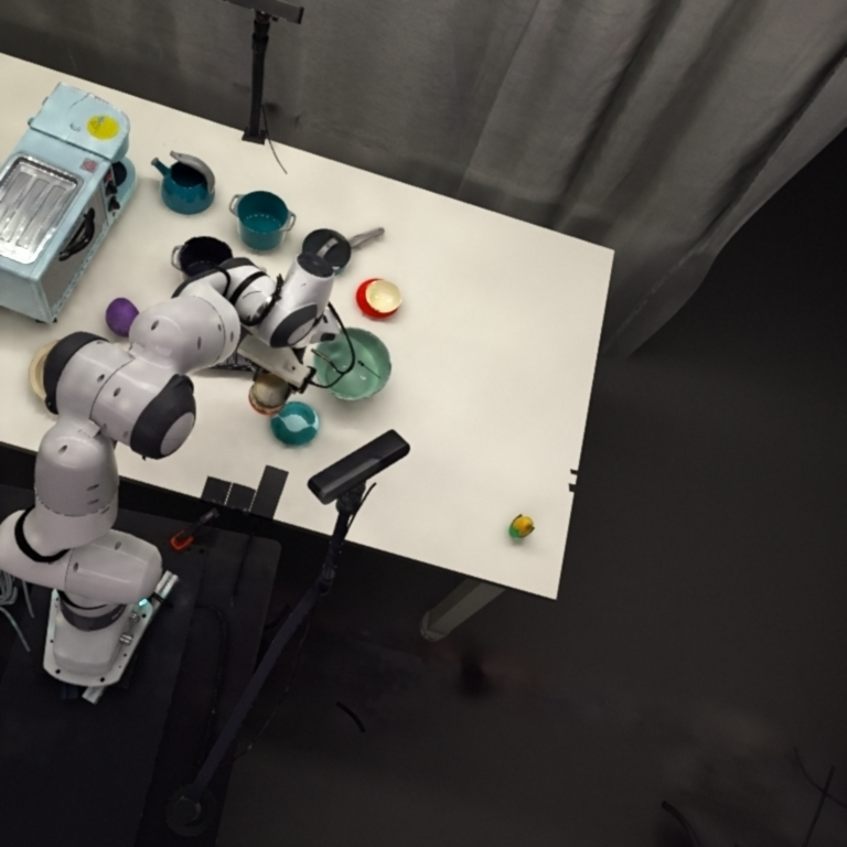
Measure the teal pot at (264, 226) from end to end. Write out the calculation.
Physical size ≈ 13.1 cm
Edges: (254, 191), (275, 247)
Apparent size = √((275 − 254)² + (247 − 191)²) = 60 px
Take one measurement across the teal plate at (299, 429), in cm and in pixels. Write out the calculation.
Physical size ≈ 10.1 cm
Edges: (279, 440), (311, 408)
Apparent size = √((311 − 279)² + (440 − 408)²) = 45 px
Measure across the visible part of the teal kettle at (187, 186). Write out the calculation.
Physical size ≈ 14.2 cm
Edges: (178, 153), (195, 213)
Apparent size = √((195 − 178)² + (213 − 153)²) = 62 px
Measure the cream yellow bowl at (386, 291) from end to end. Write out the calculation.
Physical size ≈ 8.0 cm
Edges: (366, 296), (401, 296)
Apparent size = 401 − 366 = 35 px
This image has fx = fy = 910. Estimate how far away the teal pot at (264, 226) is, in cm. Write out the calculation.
Distance = focal length × physical size ÷ apparent size = 910 × 13.1 ÷ 60 = 198.7 cm
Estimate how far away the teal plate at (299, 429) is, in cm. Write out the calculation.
Distance = focal length × physical size ÷ apparent size = 910 × 10.1 ÷ 45 = 204.2 cm
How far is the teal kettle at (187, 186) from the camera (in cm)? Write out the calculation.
Distance = focal length × physical size ÷ apparent size = 910 × 14.2 ÷ 62 = 208.4 cm
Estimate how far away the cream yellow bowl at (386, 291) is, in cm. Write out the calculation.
Distance = focal length × physical size ÷ apparent size = 910 × 8.0 ÷ 35 = 208.0 cm
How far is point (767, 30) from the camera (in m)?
1.822
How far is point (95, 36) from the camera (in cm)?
234.7
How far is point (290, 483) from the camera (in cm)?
189.0
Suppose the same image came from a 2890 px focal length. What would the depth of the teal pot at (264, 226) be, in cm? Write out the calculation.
Distance = focal length × physical size ÷ apparent size = 2890 × 13.1 ÷ 60 = 631.0 cm
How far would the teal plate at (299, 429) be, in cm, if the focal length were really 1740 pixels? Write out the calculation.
Distance = focal length × physical size ÷ apparent size = 1740 × 10.1 ÷ 45 = 390.5 cm
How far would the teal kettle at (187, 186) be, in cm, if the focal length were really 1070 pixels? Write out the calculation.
Distance = focal length × physical size ÷ apparent size = 1070 × 14.2 ÷ 62 = 245.1 cm
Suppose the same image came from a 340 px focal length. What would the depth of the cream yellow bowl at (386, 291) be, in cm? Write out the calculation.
Distance = focal length × physical size ÷ apparent size = 340 × 8.0 ÷ 35 = 77.7 cm
